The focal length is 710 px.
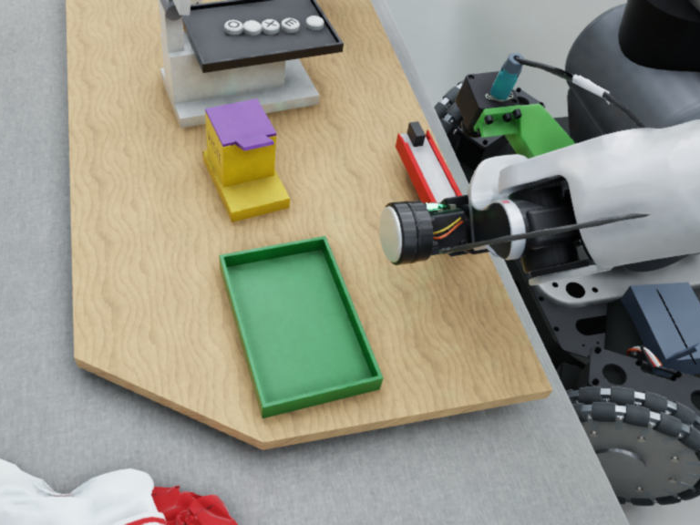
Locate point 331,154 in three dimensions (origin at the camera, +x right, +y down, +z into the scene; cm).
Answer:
(-1.7, -9.6, 63.6)

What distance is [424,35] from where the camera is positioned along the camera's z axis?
57.94 inches

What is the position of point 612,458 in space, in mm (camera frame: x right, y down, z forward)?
(290, 217, 795)

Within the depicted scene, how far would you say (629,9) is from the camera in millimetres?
689

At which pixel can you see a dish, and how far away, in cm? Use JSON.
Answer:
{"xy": [316, 363], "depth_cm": 49.8}

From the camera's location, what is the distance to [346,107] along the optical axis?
679 millimetres

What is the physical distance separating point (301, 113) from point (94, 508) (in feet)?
1.286

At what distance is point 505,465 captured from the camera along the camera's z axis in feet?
1.682

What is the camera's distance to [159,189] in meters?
0.586

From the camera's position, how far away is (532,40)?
150.5 centimetres

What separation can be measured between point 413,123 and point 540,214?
0.721 feet

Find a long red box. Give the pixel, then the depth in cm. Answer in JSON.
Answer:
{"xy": [424, 191], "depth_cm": 57.7}

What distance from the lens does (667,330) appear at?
850mm

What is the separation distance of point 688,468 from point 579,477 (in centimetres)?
32.0

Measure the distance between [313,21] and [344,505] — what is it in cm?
41.1

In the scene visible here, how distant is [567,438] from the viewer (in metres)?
0.553

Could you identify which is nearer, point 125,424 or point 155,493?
point 155,493

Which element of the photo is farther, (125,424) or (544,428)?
(544,428)

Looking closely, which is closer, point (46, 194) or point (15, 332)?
point (15, 332)
